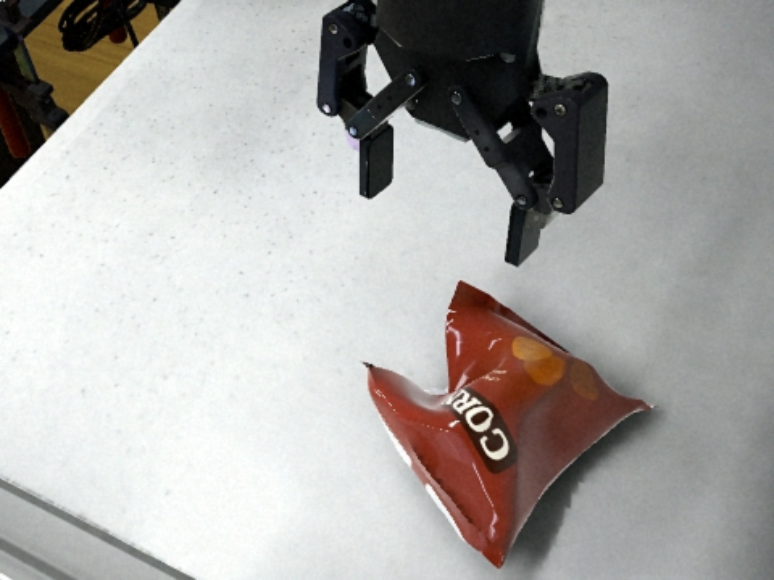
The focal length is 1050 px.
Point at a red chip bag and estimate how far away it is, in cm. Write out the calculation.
Pixel: (494, 405)
Edges: (417, 477), (552, 340)
Span in the image = sqrt((552 - 417)**2 + (477 - 340)**2) = 192 px
Physical span ~ 10.9 cm
Depth = focal length * physical span / span in the image = 1050 * 10.9 / 192 = 59.6 cm
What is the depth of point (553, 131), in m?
0.454
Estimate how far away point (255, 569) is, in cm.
58.1
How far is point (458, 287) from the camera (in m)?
0.628
